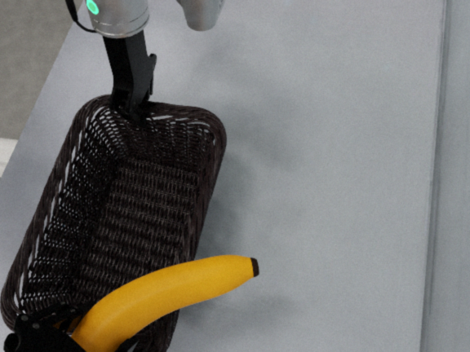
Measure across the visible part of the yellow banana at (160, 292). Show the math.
True size: about 3.7 cm
Edges: (150, 272), (171, 312)
Size in pixels = sqrt((171 - 150)^2 + (312 - 272)^2) = 45 px
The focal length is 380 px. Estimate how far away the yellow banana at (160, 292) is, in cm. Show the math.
Depth = focal length * true size / size in pixels = 380 * 3.7 / 45 = 31.2 cm
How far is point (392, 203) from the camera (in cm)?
50.0
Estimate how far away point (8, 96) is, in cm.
156.0
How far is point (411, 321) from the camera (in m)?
0.449
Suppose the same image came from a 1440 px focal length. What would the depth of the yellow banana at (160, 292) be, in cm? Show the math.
Depth = focal length * true size / size in pixels = 1440 * 3.7 / 45 = 118.4 cm
